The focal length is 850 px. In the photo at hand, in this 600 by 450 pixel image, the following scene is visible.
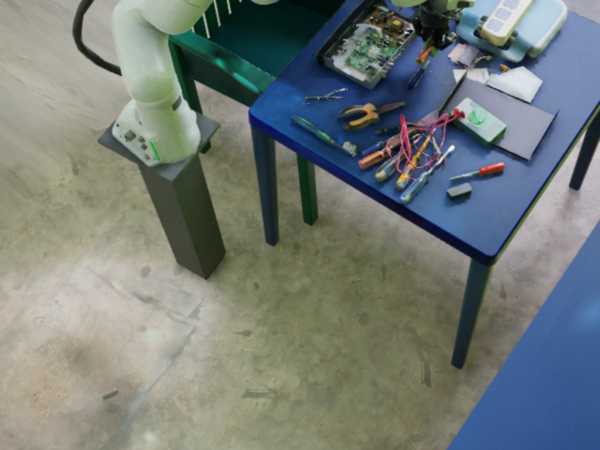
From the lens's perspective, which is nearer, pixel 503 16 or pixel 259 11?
pixel 503 16

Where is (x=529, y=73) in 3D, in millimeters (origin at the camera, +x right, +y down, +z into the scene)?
(581, -384, 2150)

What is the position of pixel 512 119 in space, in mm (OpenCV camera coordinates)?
(524, -261, 2095)

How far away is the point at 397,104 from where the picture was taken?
6.990 ft

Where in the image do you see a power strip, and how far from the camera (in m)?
(502, 14), 2.158 m

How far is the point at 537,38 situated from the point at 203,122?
873 millimetres

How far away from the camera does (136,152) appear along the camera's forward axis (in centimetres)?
208.4

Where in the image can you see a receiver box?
(347,44)

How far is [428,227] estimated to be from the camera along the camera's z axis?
198.8cm

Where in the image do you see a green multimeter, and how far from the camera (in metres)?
(487, 129), 2.053 metres

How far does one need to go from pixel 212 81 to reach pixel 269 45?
221 mm

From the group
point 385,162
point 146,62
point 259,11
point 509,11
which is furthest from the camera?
point 259,11

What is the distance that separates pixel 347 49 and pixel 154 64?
67.0cm

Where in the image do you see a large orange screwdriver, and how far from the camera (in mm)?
[375, 157], 2043 mm

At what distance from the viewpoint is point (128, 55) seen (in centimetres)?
175.0

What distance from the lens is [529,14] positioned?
2199 mm

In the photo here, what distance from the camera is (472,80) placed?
7.087 feet

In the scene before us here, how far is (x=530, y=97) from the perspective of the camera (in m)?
2.114

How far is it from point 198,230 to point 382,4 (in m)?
0.819

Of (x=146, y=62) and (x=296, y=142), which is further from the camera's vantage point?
(x=296, y=142)

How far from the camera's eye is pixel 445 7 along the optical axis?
196.6 centimetres
